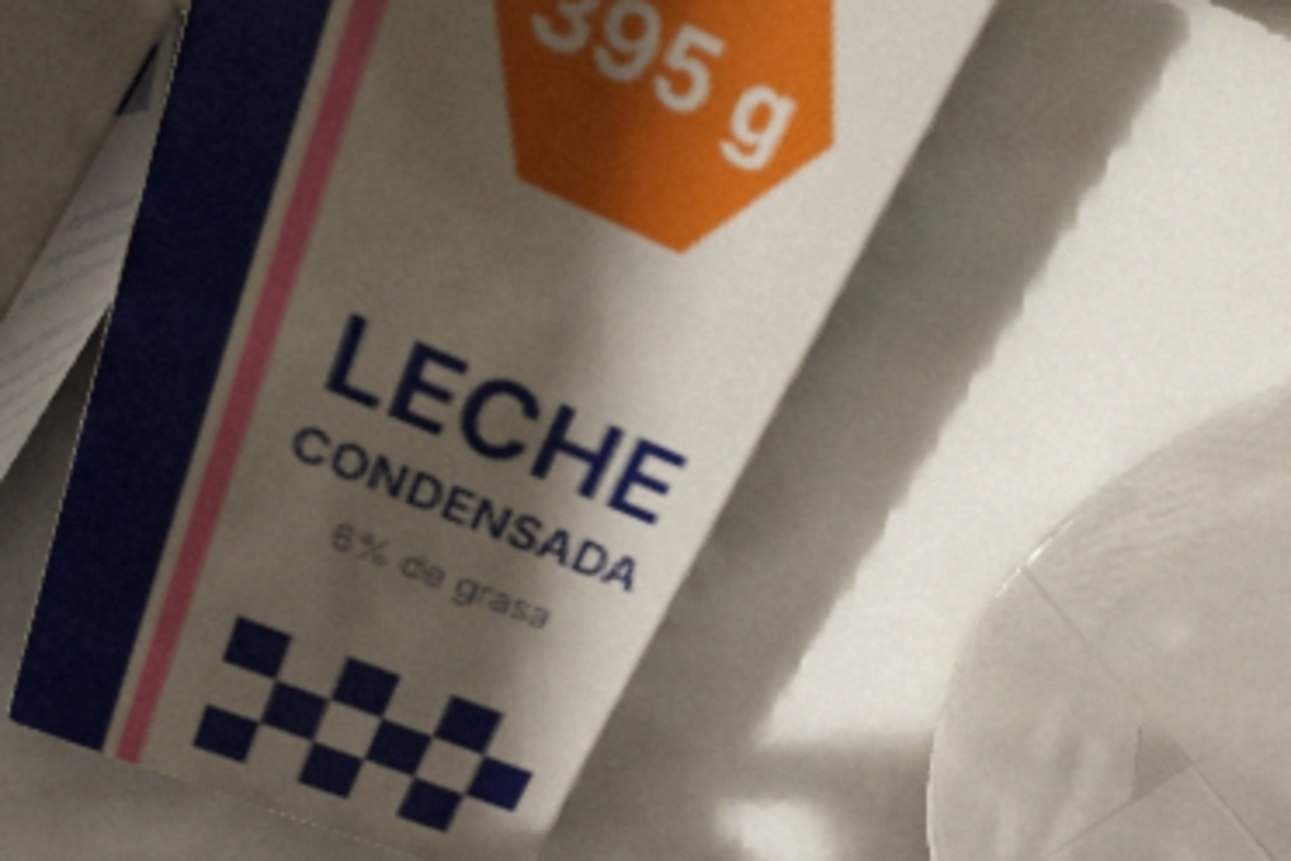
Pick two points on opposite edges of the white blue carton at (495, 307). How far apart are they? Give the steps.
Physical size ≈ 6.1 cm
Opposite edges: (142, 190), (780, 403)
Apparent size = √((780 − 142)² + (403 − 190)²) = 673 px
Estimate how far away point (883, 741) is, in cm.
17.2
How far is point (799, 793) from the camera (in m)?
0.176
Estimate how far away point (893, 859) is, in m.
0.182
